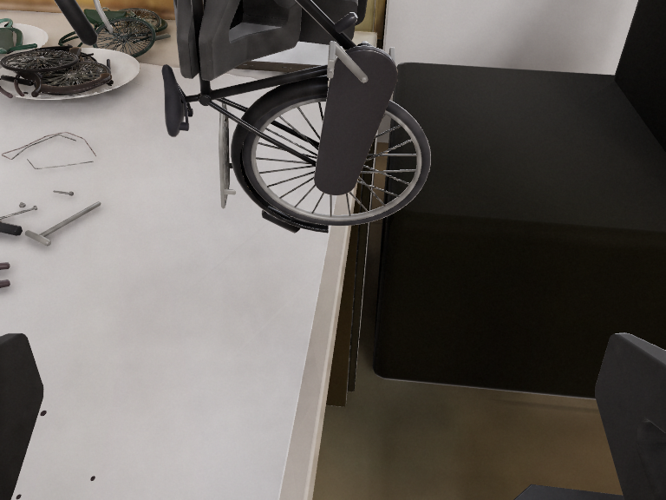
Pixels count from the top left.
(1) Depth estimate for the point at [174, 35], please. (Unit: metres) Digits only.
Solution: 0.714
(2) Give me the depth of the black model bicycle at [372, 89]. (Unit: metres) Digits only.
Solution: 0.184
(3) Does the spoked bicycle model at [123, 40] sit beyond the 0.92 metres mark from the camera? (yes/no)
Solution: no
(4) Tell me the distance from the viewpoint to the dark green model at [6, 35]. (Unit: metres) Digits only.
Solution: 0.638
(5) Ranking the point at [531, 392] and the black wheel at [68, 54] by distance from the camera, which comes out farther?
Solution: point at [531, 392]
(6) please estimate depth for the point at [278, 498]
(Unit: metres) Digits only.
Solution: 0.249
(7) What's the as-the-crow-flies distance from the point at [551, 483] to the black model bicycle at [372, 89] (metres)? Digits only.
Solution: 1.079
